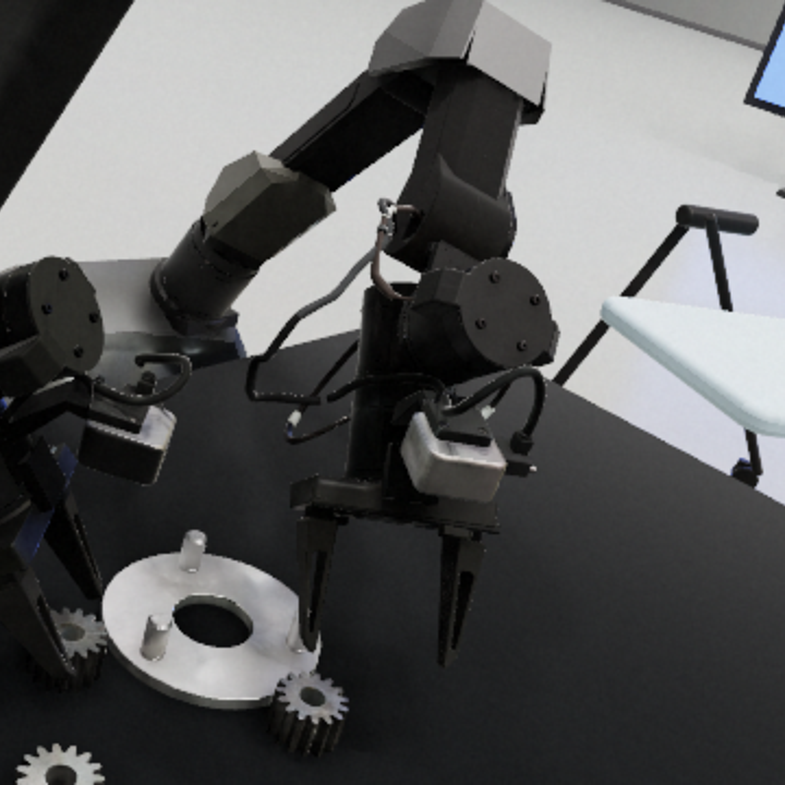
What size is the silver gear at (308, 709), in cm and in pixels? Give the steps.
True size ~ 4.5 cm
Opposite edges: (295, 749), (320, 673)
Size in the image = sqrt((320 - 295)**2 + (749 - 673)**2) = 80 px
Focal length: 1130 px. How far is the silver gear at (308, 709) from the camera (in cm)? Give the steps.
Distance from the camera = focal length * true size / size in the image = 1130 * 4.5 / 80 = 63.6 cm
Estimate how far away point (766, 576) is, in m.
0.930
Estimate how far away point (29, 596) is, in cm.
56.6
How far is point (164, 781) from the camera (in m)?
0.581
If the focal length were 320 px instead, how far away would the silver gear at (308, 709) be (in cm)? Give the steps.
Distance from the camera = focal length * true size / size in the image = 320 * 4.5 / 80 = 18.0 cm
